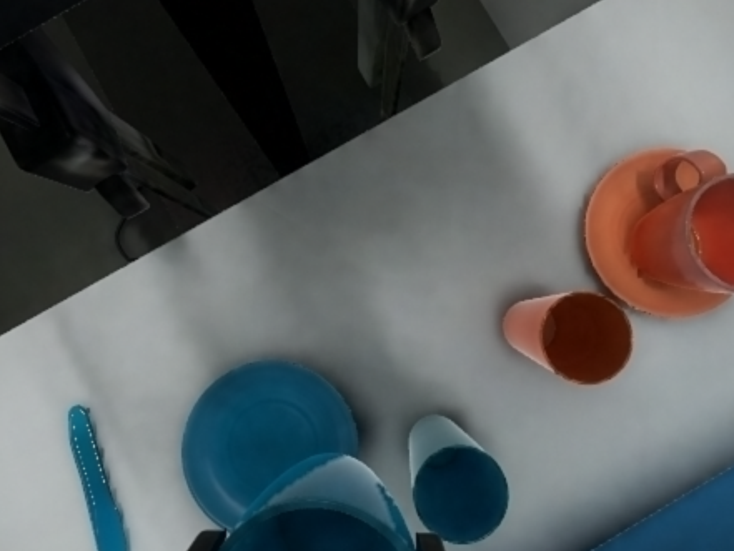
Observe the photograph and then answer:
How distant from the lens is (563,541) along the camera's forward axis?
199 millimetres

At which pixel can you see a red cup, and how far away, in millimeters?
[718, 212], 191 millimeters

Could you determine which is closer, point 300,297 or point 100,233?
point 300,297

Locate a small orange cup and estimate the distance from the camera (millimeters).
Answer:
[565,325], 194 millimeters

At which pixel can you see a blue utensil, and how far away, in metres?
(112, 528), 0.193 metres

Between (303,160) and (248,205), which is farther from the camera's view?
(303,160)

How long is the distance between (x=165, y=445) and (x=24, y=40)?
0.21 meters

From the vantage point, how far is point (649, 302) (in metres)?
0.20

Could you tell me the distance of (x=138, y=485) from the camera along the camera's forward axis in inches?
7.77

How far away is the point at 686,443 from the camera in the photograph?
203 millimetres

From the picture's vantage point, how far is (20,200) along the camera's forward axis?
0.86 m

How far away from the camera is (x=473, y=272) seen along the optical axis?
20.7cm

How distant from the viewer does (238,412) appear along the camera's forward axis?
0.644ft

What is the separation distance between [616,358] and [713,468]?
12.4cm

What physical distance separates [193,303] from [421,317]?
13.8 centimetres

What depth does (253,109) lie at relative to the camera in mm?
428

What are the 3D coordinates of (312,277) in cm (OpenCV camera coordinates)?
(-3.3, 0.1, 20.5)

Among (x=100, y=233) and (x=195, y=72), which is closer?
(x=195, y=72)

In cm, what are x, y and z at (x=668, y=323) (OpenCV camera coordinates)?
(18.0, 2.9, 20.6)

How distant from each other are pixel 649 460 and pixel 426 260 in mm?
174
